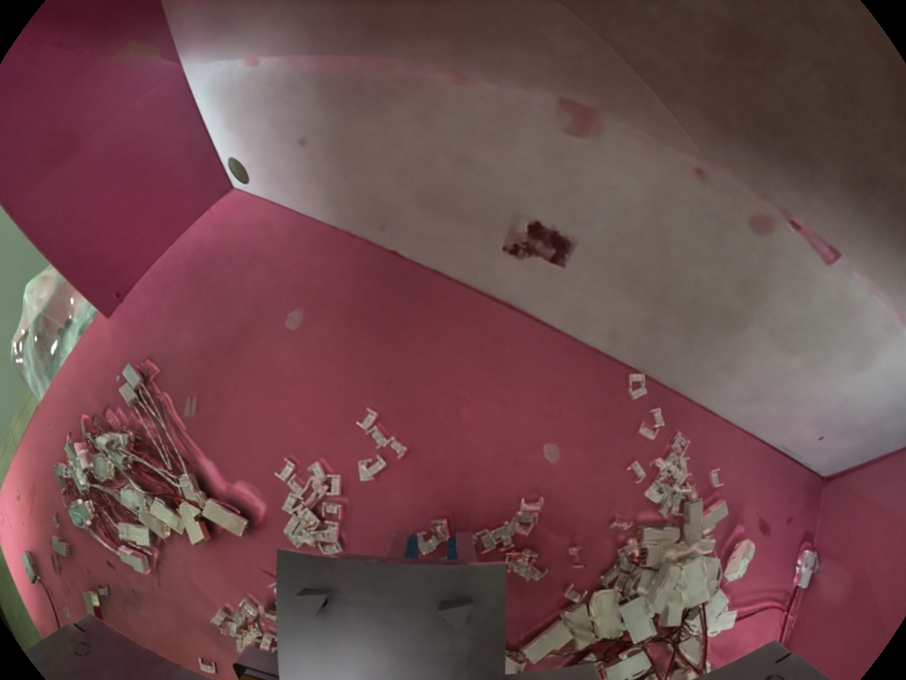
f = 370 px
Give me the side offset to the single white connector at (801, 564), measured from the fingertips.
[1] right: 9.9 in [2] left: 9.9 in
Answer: [1]
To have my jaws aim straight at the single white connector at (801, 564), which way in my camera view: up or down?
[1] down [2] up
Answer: [1]
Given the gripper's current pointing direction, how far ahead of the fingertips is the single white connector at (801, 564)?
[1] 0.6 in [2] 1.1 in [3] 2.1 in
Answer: [1]
